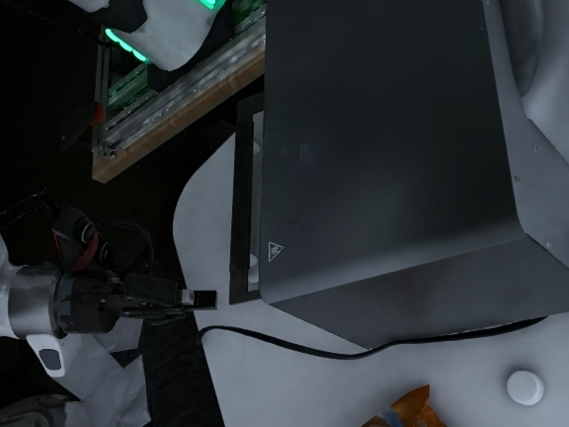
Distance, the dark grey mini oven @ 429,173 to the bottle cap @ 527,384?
22.1 cm.
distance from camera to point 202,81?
98.7 cm.
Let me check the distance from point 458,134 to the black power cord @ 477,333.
21.8 cm.
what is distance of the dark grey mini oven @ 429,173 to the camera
41.3 cm.
